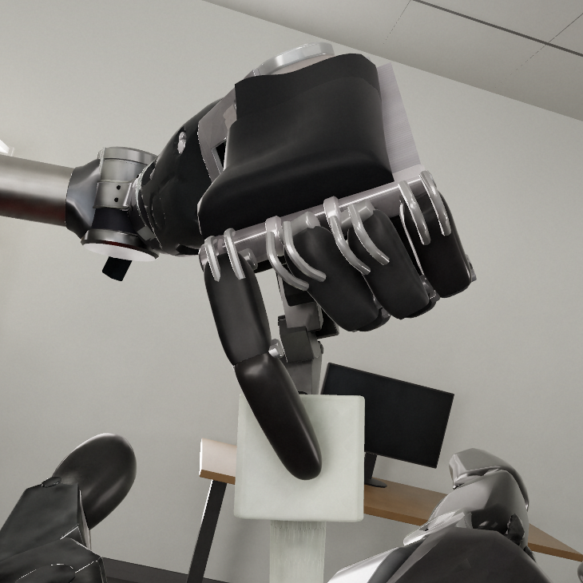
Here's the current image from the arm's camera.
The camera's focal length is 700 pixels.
Prompt: Now find how far pixel (294, 247) is from pixel (69, 200). I need it in centimetres. Roughly is fine. Use a full sentence.
Response: Pixel (69, 200) and pixel (294, 247) sit about 37 cm from each other.

Prompt: Now find how far pixel (270, 80) is from pixel (252, 169). I need it in centimetres. Roughly is fine. Use a full sentence.
Response: Pixel (252, 169) and pixel (270, 80) sit about 7 cm from each other.

Prompt: Now find how far pixel (405, 147) is from pixel (303, 243). I need it in centimetres. Roughly is fine. Use a full sentence.
Response: Pixel (303, 243) and pixel (405, 147) sit about 5 cm from each other.

